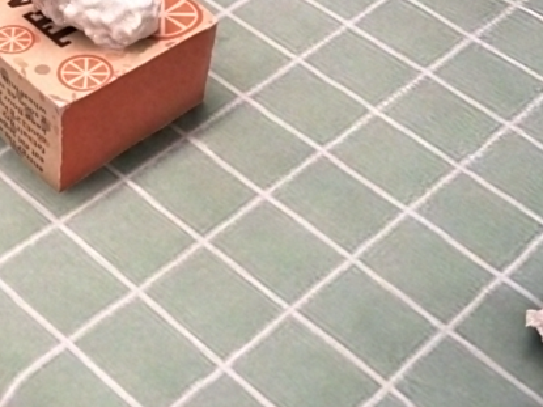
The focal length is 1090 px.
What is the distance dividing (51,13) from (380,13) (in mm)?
191

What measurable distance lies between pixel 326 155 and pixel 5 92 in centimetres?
14.5

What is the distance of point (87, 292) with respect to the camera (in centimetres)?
42.3

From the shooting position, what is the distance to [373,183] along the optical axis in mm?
483

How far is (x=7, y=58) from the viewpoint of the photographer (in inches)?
16.99

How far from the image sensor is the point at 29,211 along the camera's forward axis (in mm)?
447

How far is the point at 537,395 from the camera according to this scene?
0.42 m

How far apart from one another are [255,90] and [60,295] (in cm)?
14.9

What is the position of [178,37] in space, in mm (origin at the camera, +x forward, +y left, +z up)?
(452, 39, 69)

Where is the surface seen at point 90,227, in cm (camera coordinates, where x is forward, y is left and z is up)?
(44.6, 7.5, -1.0)

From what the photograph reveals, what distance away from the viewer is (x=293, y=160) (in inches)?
19.16

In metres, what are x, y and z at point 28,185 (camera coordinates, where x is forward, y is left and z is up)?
(0.456, 0.104, 0.008)

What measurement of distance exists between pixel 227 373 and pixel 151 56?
0.435 ft

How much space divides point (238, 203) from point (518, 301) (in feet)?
0.39

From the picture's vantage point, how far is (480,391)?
0.42m

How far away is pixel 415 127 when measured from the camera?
510 millimetres

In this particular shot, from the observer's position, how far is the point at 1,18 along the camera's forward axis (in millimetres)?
447
